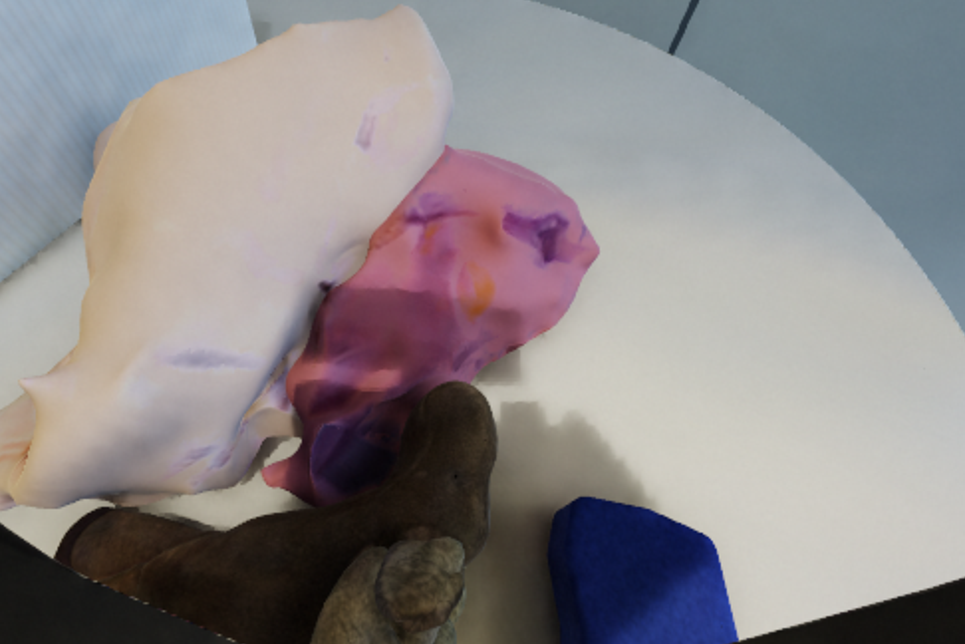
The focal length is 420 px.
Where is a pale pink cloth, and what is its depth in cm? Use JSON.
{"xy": [225, 177], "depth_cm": 16.4}
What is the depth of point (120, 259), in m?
0.156
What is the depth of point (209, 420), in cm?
16.1
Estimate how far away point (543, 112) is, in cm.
37.8
